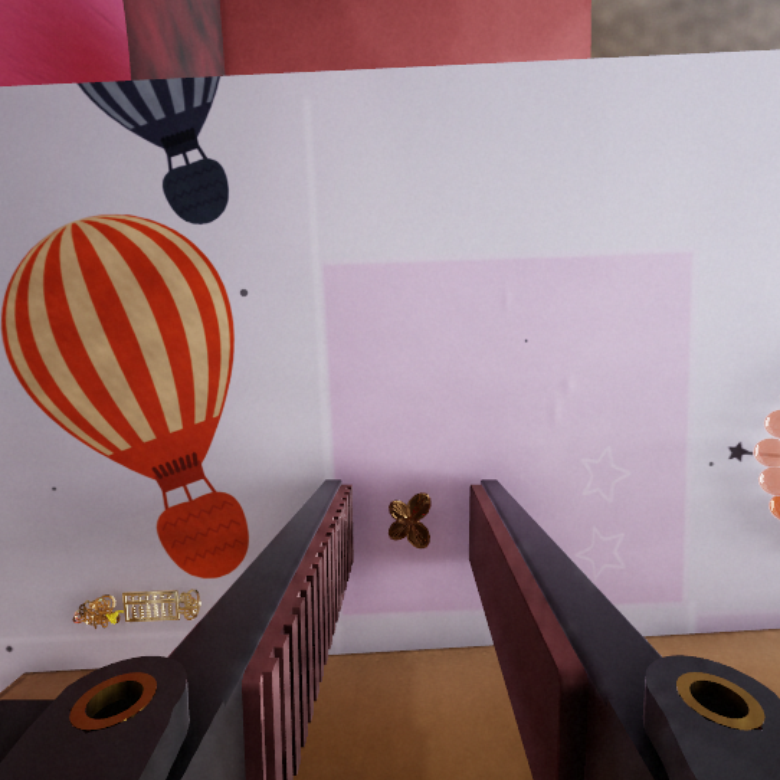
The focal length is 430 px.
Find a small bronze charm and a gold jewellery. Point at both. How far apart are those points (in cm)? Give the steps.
Small bronze charm: pixel (402, 514), depth ≈ 11.7 cm
Gold jewellery: pixel (91, 615), depth ≈ 11.7 cm
Gap across the image ≈ 8.8 cm
Depth gap = 11.7 - 11.7 = 0.0 cm
Straight-line distance = sqrt(gap across the image^2 + depth gap^2) = sqrt(8.8^2 + 0.0^2) = 8.8 cm
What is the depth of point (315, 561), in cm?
7.2
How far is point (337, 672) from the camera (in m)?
0.115
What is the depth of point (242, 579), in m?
0.064
